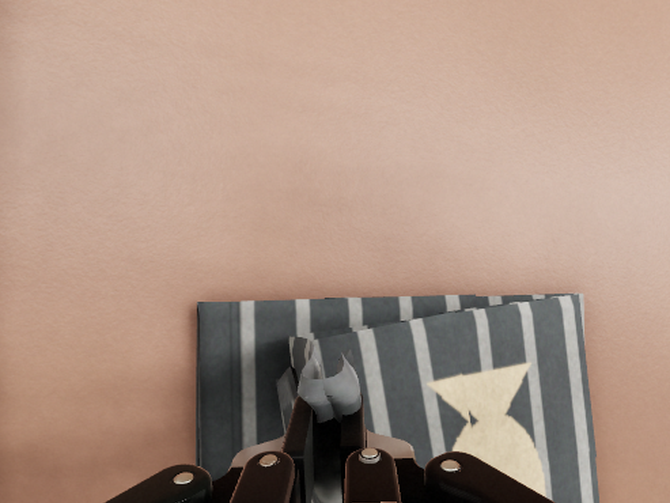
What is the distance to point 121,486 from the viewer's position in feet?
0.739

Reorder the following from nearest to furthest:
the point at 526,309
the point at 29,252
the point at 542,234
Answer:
1. the point at 29,252
2. the point at 526,309
3. the point at 542,234

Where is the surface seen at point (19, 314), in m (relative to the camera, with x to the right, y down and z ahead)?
(-0.137, 0.028, 0.222)

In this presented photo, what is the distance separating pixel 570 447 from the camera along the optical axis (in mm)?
247

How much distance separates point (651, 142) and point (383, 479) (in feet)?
0.918

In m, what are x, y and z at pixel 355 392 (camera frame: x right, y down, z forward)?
(0.006, 0.041, 0.141)

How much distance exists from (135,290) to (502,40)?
23.2cm

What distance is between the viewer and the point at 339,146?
0.827ft

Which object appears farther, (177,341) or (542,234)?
(542,234)

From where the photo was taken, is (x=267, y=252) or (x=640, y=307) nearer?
(x=267, y=252)

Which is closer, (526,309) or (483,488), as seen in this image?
(483,488)

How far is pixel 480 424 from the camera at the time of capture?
0.235 meters

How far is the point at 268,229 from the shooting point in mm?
243

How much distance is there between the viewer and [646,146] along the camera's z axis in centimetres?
28.6

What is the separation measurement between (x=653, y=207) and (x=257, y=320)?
0.240m

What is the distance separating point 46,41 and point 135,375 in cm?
15.5

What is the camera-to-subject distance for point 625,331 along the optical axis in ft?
0.908

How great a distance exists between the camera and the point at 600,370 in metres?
0.272

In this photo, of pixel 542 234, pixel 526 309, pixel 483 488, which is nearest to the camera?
pixel 483 488

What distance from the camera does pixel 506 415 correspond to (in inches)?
9.40

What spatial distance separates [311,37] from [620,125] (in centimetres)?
18.5

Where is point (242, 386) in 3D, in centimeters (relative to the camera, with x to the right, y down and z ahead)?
(-4.2, 6.3, 22.8)

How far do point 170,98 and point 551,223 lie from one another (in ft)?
0.687
